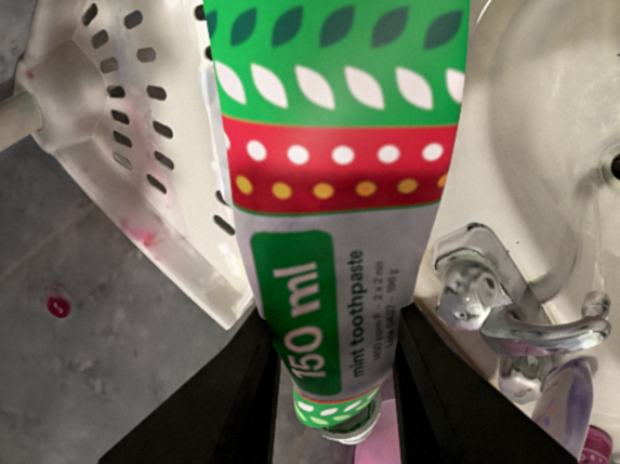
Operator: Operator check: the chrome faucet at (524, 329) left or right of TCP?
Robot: right
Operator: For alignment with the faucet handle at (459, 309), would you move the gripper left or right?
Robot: right
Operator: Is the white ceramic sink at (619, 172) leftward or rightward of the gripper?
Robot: right
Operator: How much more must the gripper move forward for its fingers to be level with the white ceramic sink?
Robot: 0.250m
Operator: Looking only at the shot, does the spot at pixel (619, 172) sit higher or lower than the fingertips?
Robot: higher
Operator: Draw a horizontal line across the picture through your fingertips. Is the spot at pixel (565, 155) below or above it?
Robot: above
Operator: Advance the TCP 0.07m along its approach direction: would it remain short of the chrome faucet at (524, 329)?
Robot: yep
